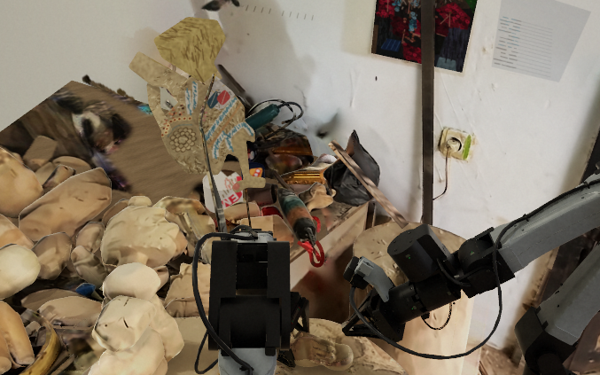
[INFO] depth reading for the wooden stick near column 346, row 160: 1.596m
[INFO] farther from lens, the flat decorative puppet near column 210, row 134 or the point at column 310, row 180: the point at column 310, row 180
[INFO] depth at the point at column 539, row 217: 0.842m
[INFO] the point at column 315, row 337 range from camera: 1.039m
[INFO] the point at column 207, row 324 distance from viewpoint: 0.598m
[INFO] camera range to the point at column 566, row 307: 0.877m
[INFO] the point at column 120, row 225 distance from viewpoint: 1.372m
